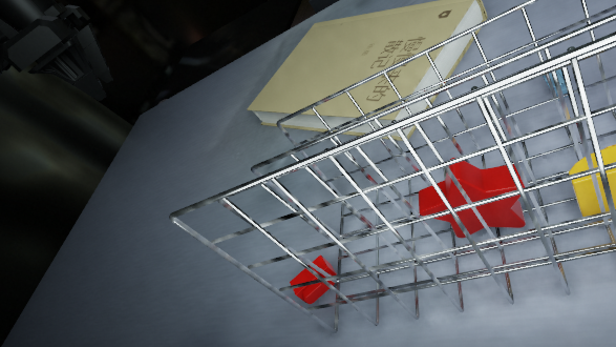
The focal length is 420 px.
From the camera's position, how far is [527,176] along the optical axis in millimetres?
286

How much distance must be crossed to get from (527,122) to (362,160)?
0.464 feet

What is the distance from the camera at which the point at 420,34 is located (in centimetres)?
41.4

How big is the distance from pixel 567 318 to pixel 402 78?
0.237 metres

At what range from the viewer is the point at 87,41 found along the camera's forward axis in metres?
0.569

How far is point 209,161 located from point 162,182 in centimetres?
9.7

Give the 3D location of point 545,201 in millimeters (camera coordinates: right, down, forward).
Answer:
(151, 18, 268)

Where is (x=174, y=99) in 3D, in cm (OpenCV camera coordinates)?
(-26.0, -14.4, 83.4)

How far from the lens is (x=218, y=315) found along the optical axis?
378 millimetres

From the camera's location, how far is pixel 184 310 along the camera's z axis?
0.411m

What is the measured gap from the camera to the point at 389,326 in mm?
276

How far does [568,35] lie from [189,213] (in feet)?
1.442

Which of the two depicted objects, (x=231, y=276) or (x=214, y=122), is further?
(x=214, y=122)

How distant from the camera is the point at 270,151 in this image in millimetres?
502

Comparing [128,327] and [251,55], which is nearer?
[128,327]

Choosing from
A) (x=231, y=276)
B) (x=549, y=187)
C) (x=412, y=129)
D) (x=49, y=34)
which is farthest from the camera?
(x=49, y=34)

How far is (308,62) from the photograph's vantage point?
52.0 centimetres
